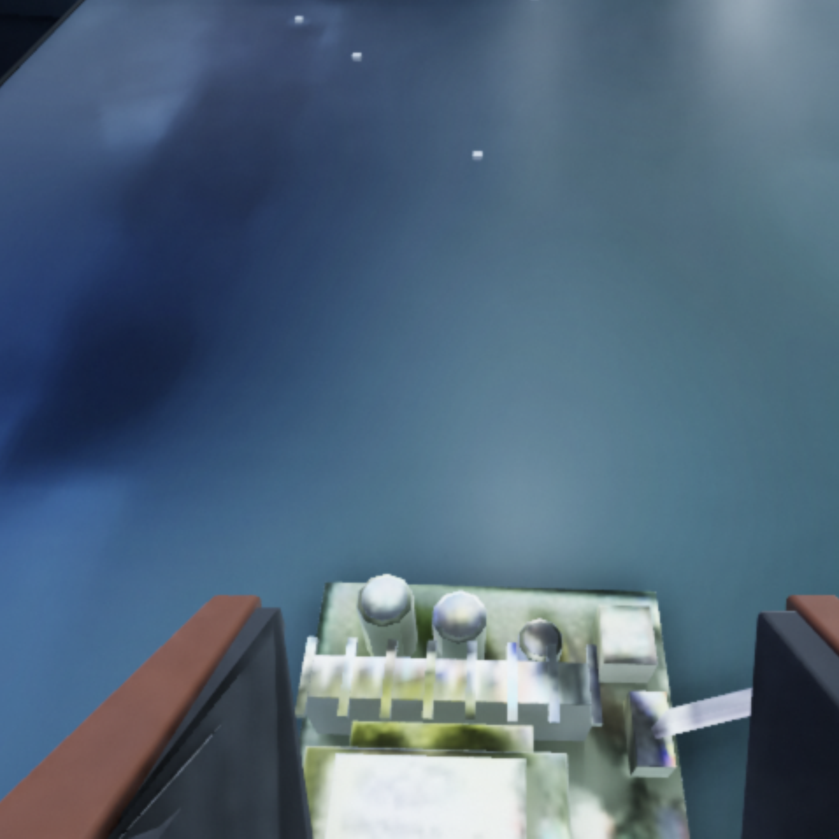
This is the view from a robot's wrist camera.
<question>what's the in-plane offset to the spot at <815, 267> from the tool tip's line
In cm, please. Reply in plain English.</question>
<answer>10.1 cm to the right and 4.4 cm up should do it.</answer>
<question>Current distance from fingertips to the spot at <473, 583>? In cm, please. Reply in plain English.</question>
<answer>The fingertips are 9.5 cm from the spot at <473, 583>.</answer>
<question>alignment move for the spot at <164, 185>? In cm, please. Reply in plain English.</question>
<answer>Approximately 11.3 cm to the left and 7.2 cm up.</answer>
<question>What's the approach distance from the fingertips to the spot at <815, 267>? In cm, please. Reply in plain English.</question>
<answer>17.7 cm or so.</answer>
